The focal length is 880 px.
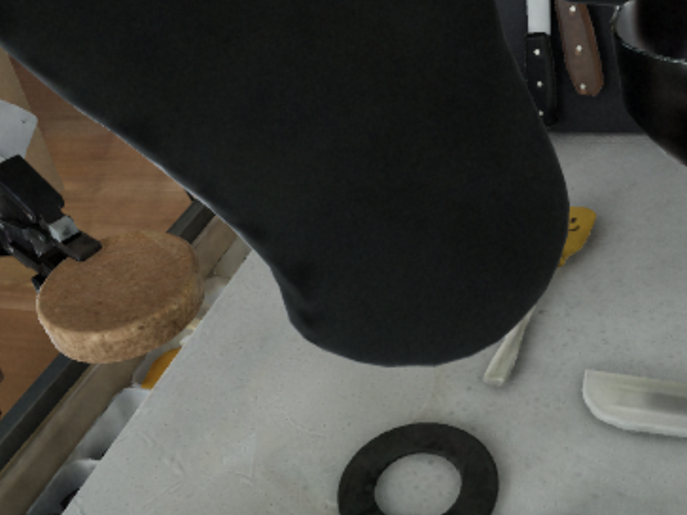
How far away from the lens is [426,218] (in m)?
0.26

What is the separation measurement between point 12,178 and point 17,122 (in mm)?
127

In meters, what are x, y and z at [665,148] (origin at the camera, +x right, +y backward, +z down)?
(0.073, -0.194, -0.025)

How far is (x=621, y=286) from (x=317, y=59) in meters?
0.60

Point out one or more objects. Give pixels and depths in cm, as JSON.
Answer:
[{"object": "dark handled scraper", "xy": [614, 396], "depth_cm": 65.0}, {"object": "brown round lid", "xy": [112, 303], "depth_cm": 64.0}]

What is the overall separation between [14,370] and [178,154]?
7.459 ft

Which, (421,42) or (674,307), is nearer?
(421,42)

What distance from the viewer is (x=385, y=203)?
0.25 meters

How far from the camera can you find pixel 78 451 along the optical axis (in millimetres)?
904

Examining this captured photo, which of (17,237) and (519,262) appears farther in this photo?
(17,237)

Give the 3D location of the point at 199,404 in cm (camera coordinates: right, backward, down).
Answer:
(-11.7, -75.1, 12.0)

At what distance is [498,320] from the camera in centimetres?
30.0

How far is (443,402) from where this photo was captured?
2.279 ft

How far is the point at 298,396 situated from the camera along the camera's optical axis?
734 millimetres

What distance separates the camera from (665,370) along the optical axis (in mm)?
672

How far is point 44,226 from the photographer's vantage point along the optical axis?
70.2cm

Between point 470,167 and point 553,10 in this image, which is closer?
point 470,167

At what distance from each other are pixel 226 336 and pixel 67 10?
0.64 m
